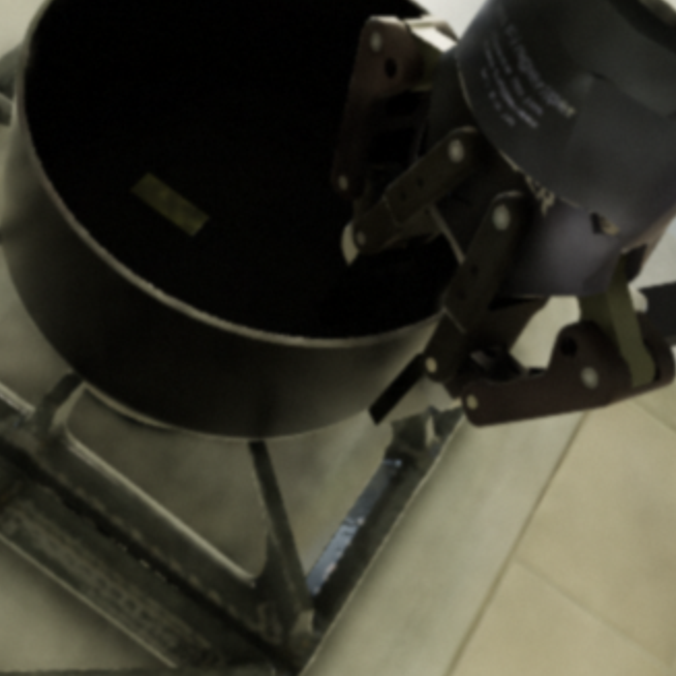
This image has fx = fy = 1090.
Depth reading at the spot at pixel [627, 658] (meters)? No need to be exact. 0.44m
which of the spot at pixel [267, 187] and the spot at pixel [29, 557] does the camera see from farther away The spot at pixel [267, 187]
Okay, the spot at pixel [319, 393] versus the spot at pixel [637, 536]: which one's closer to the camera? The spot at pixel [319, 393]
What distance is the spot at pixel [94, 284] from the camera at (meters)? No need to be exact. 0.34m
Give an estimate of the distance between the spot at pixel [490, 257] and the spot at pixel [637, 536]. Answer in meters. No need to be exact. 0.22m
